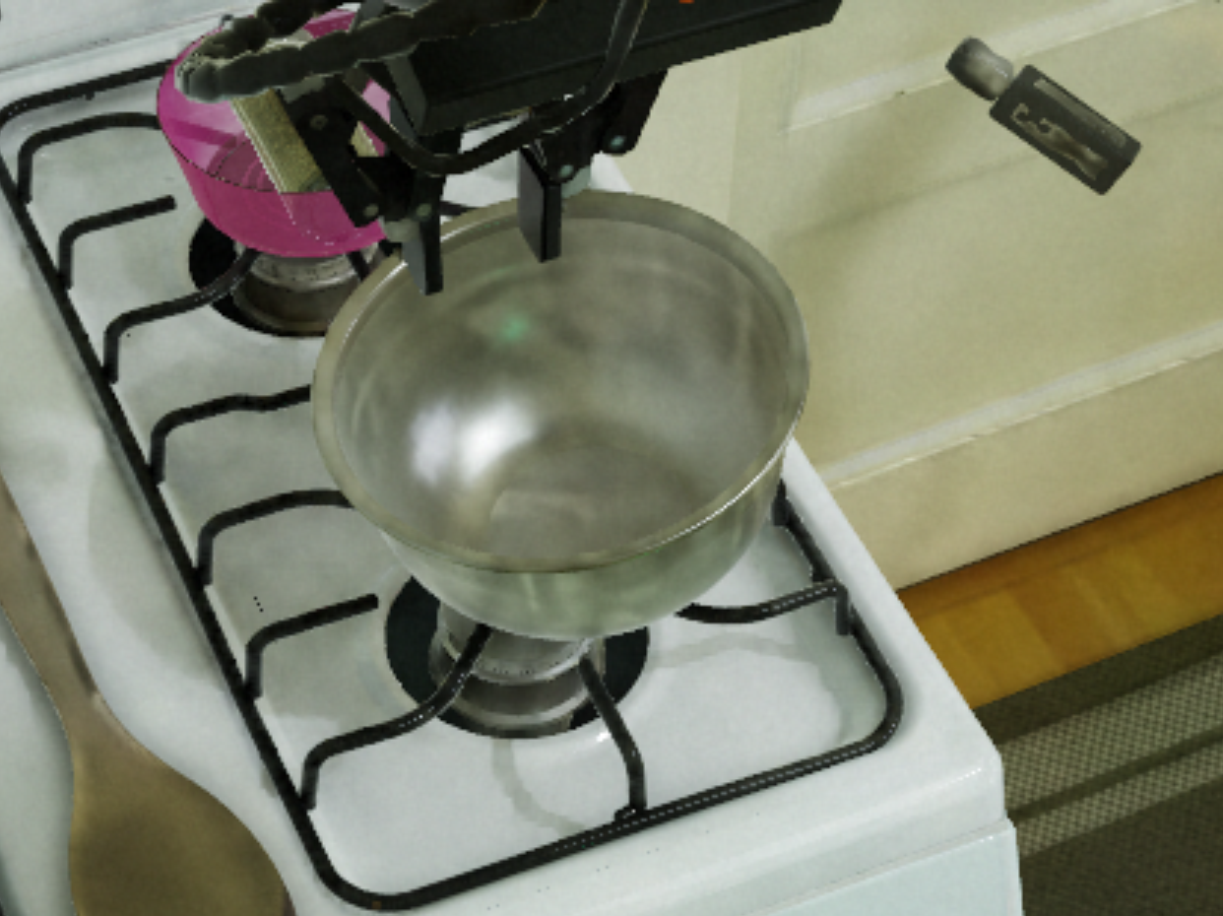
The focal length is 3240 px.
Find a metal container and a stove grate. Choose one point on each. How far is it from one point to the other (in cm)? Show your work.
Metal container: pixel (586, 450), depth ≈ 123.8 cm
Stove grate: pixel (308, 497), depth ≈ 122.3 cm
Gap in the image plane ≈ 10.6 cm
Depth gap = 123.8 − 122.3 = 1.5 cm
Total distance = √(gap in the image plane² + depth gap²) = √(10.6² + 1.5²) = 10.7 cm
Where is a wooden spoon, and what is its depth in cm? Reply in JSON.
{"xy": [181, 890], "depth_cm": 113.1}
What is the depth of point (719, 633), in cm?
125.5
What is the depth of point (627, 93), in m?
1.070
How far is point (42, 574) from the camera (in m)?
1.216
